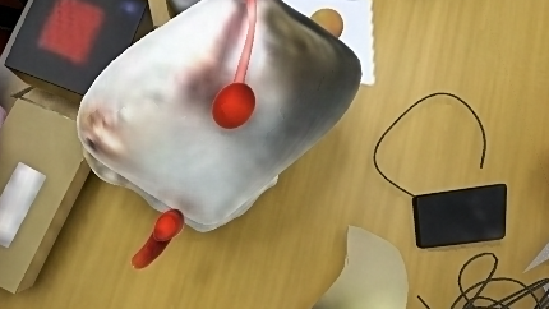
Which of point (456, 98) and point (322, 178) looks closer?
point (322, 178)

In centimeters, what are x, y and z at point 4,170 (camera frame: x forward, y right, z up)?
(31.7, -25.3, -1.7)

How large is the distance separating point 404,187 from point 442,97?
0.110m

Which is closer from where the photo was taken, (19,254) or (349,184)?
(19,254)

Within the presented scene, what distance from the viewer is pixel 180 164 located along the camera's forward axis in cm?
23.6

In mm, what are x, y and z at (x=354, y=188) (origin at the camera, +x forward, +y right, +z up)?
(428, 77, -33)

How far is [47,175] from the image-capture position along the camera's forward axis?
1.062ft

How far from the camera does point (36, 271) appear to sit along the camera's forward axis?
1.111ft

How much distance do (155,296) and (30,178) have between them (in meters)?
0.167

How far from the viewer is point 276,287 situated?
1.309 ft

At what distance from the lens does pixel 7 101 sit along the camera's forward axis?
1.198ft

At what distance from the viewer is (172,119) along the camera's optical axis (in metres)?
0.207

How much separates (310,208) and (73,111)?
274 millimetres

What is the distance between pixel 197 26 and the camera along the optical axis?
0.204 m

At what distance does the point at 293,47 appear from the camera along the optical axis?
8.95 inches

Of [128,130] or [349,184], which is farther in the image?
[349,184]

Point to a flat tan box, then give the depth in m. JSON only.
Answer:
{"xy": [30, 167], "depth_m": 0.320}

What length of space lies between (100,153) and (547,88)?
1.573ft
